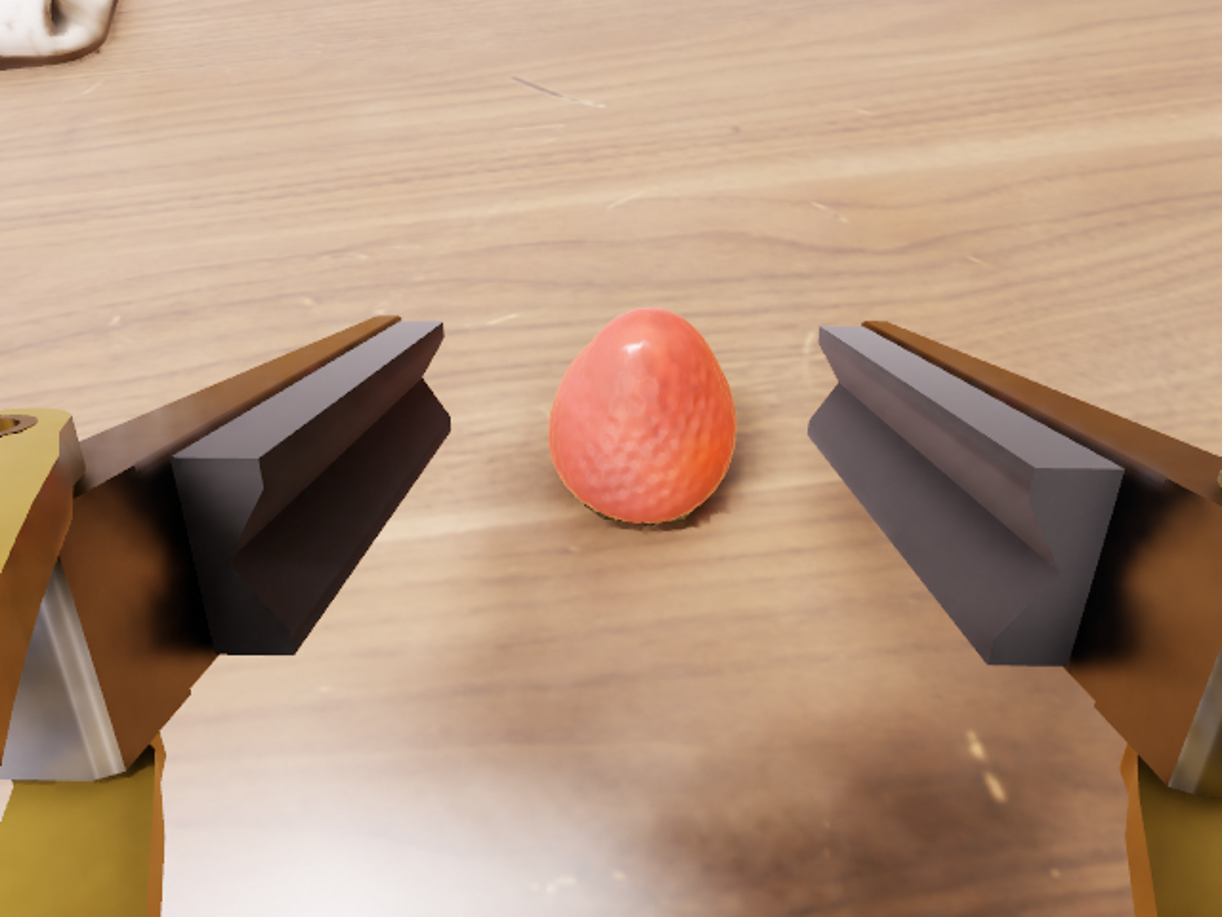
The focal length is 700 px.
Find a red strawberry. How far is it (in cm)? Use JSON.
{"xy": [663, 446], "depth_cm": 13.7}
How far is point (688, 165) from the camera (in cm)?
22.7
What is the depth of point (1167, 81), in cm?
24.6
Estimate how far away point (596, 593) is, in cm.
15.4
